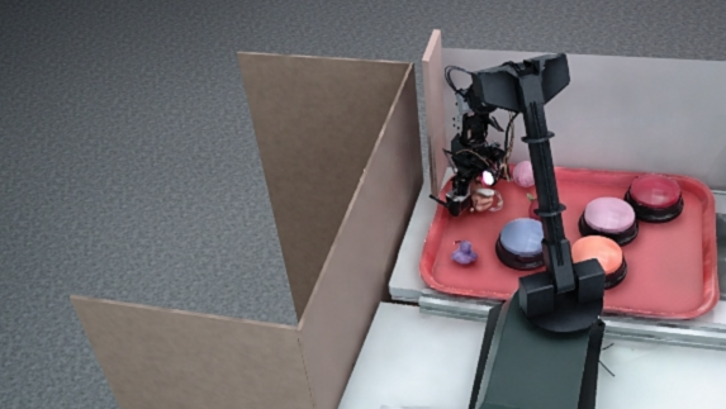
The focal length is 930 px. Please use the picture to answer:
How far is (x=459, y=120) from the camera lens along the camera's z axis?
1.369 metres

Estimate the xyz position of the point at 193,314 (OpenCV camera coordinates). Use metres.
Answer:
(-0.199, 0.129, 1.089)

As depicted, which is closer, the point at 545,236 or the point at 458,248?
the point at 545,236

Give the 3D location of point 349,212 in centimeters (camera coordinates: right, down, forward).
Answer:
(-1.8, 1.0, 119.8)

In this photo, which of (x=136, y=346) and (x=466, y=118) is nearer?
(x=136, y=346)

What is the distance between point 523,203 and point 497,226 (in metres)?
0.068

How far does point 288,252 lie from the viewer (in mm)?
1823

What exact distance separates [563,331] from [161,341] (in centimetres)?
49.0

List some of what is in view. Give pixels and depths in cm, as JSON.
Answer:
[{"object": "red button", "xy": [653, 207], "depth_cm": 138.6}, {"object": "red tray", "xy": [681, 276], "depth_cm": 131.2}]

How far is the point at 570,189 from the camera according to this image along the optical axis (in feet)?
4.852

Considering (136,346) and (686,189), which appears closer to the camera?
(136,346)

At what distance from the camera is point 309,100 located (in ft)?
5.100

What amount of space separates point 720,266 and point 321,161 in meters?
0.684

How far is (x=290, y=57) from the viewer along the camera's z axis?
4.940 feet

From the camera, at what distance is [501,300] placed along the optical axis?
130.6 cm

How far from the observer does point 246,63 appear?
153.9 centimetres

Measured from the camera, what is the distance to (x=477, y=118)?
1.377 m

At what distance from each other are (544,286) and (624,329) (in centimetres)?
21.5
